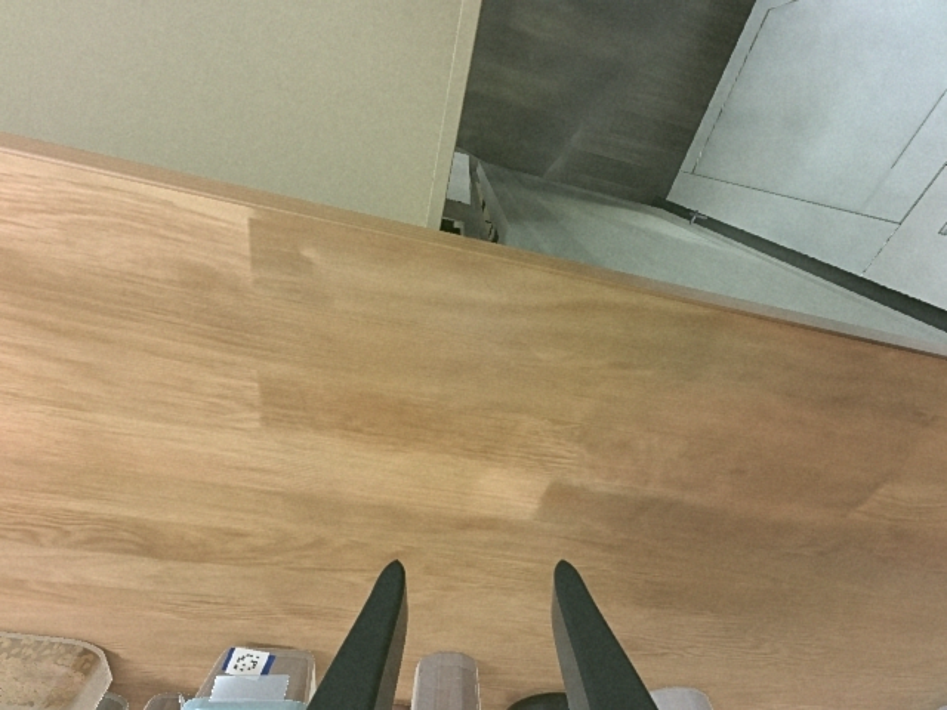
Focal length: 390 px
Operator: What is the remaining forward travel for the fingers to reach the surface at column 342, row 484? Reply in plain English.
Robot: I'd say 147mm.
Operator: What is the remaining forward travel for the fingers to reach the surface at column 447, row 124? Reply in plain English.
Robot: I'd say 162mm.
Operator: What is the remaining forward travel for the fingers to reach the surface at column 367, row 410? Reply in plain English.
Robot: I'd say 132mm.
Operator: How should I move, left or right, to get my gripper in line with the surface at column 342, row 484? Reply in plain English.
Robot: Left, that's it.
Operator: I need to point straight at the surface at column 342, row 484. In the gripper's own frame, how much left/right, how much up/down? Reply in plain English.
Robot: It's 94mm left and 70mm down in the gripper's frame.
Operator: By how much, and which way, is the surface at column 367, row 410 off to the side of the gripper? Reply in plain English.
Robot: 67mm left.
